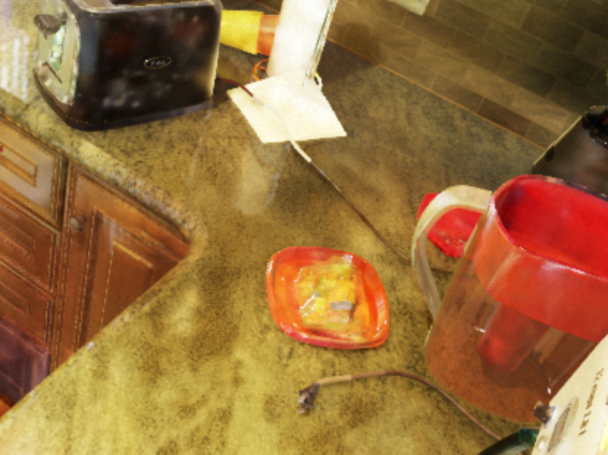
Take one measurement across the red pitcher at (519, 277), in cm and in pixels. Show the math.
Actual span: about 28.2 cm
Opposite edges: (426, 366), (606, 196)
Span in the image = sqrt((606 - 426)^2 + (366 - 196)^2) = 248 px
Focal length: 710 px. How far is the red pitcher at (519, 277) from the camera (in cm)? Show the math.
Distance from the camera = focal length * actual span / span in the image = 710 * 28.2 / 248 = 80.7 cm
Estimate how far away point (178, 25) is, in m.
1.004
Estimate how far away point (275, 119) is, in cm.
118.0
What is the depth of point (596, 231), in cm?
80.4
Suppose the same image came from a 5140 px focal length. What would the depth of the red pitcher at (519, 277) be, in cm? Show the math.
Distance from the camera = focal length * actual span / span in the image = 5140 * 28.2 / 248 = 584.5 cm
